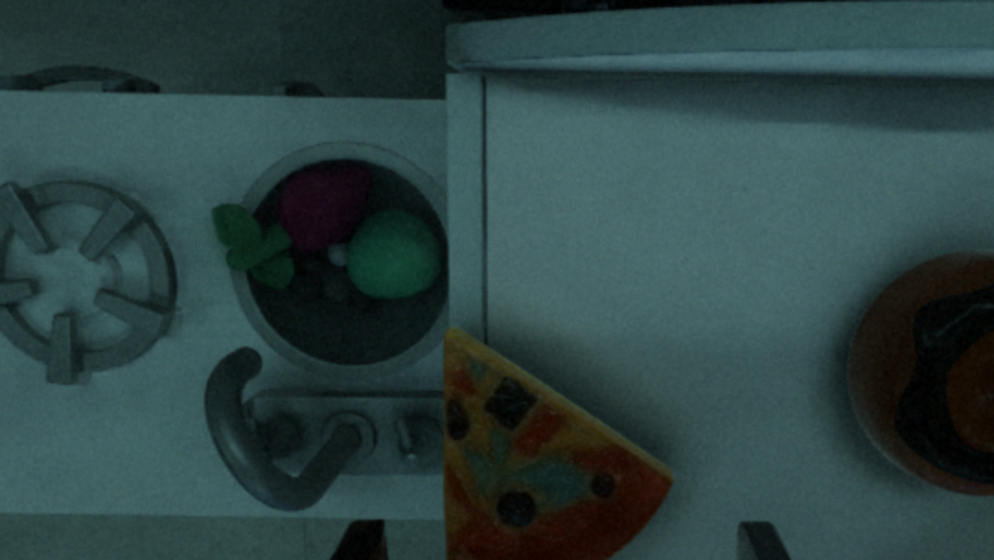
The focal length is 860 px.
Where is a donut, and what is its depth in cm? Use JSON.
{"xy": [958, 413], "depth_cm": 20.3}
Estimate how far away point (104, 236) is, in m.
0.566
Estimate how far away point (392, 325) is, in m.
0.643
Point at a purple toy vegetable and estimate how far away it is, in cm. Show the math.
Pixel: (339, 199)
Edges: (226, 257), (366, 200)
Size in pixels = sqrt((366 - 226)**2 + (257 - 200)**2) = 151 px
True size ~ 9.9 cm
Depth = focal length * true size / size in pixels = 860 * 9.9 / 151 = 56.4 cm
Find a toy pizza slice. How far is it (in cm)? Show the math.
Pixel: (547, 507)
Edges: (444, 462), (660, 462)
Size in pixels = 660 - 444 = 216 px
True size ~ 5.5 cm
Depth = focal length * true size / size in pixels = 860 * 5.5 / 216 = 21.9 cm
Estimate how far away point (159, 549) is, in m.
1.114
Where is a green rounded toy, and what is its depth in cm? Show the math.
Pixel: (389, 258)
Edges: (346, 255), (439, 255)
Size in pixels = 439 - 346 = 93 px
True size ~ 6.4 cm
Depth = focal length * true size / size in pixels = 860 * 6.4 / 93 = 59.2 cm
